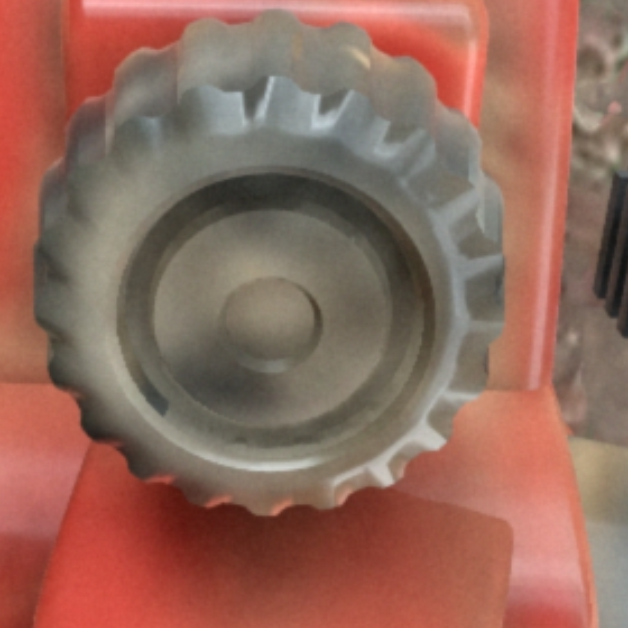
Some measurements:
Q1. distance camera the surface at 499,153
Report lengths in inches.
A1. It's 5.0 inches away.

Q2. distance camera the surface at 32,404
Report lengths in inches.
A2. It's 4.9 inches away.

Q3. distance camera the surface at 501,429
Report lengths in inches.
A3. It's 4.9 inches away.

Q4. distance camera the surface at 400,133
Report lengths in inches.
A4. It's 3.0 inches away.

Q5. distance camera the surface at 521,465
Report lengths in inches.
A5. It's 4.8 inches away.

Q6. distance camera the surface at 328,61
Report lengths in inches.
A6. It's 3.2 inches away.

Q7. How far off is the surface at 189,279 from whoever took this picture? Report lengths in inches.
A7. The camera is 3.1 inches from the surface at 189,279.

Q8. Determine the distance from the surface at 32,404 to the surface at 521,465. Report lengths in inches.
A8. Just about 2.4 inches.

